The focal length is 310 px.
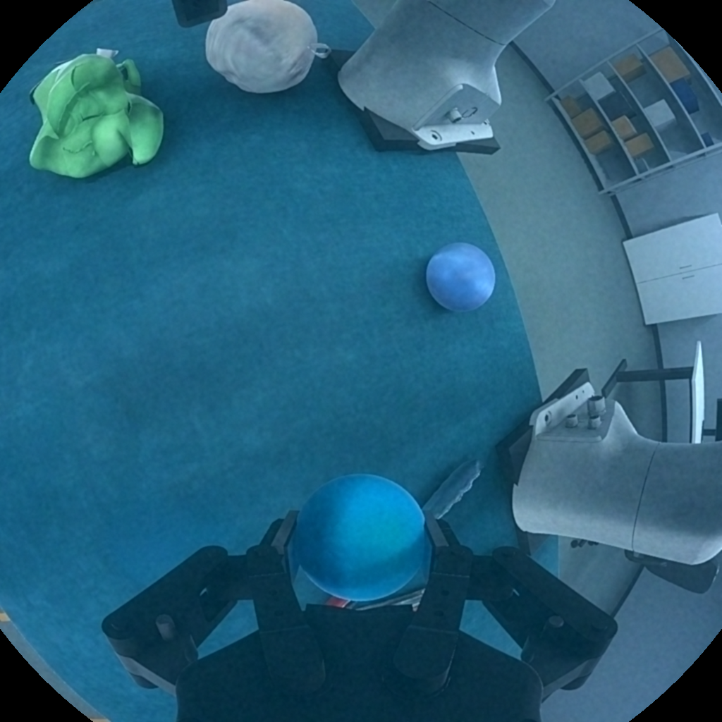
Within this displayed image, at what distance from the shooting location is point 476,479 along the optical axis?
0.286 metres

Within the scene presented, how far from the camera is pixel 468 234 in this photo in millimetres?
306

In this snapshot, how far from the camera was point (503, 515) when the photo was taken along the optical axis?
11.86 inches

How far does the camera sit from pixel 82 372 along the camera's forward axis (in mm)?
161

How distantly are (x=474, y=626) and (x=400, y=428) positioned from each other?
31.5 centimetres

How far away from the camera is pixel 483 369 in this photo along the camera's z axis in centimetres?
29.8

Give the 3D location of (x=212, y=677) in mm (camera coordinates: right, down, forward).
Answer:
(-33, 69, 36)

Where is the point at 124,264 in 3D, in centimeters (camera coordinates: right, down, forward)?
(-17.8, -7.2, 17.7)

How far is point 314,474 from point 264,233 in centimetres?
19.2

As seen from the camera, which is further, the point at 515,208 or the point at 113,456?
the point at 515,208

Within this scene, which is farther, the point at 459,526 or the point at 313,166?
the point at 459,526

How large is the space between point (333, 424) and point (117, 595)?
24.9 centimetres

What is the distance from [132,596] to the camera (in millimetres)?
152

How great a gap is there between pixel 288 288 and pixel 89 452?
0.658 feet

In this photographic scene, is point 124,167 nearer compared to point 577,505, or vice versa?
point 124,167

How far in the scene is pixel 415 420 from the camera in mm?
262

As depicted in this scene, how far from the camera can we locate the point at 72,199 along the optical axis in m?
0.154

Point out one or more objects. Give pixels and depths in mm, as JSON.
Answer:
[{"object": "blue ball", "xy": [364, 559], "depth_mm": 100}]
